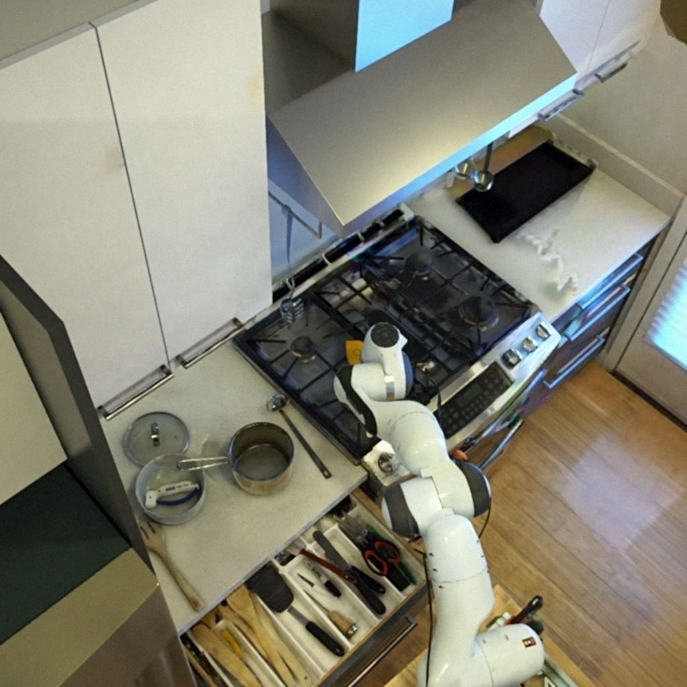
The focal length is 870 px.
Query: Let me know the depth of the hanging metal utensil at (285,303).
Result: 2.14 metres.
Query: Can you see whether the cabinet door at (211,276) or the black rectangular tray at (550,168) is farther from the camera?
Result: The black rectangular tray.
Query: How far is the black stove grate at (337,274) from me, looking through this camera?
Result: 2.67 metres.
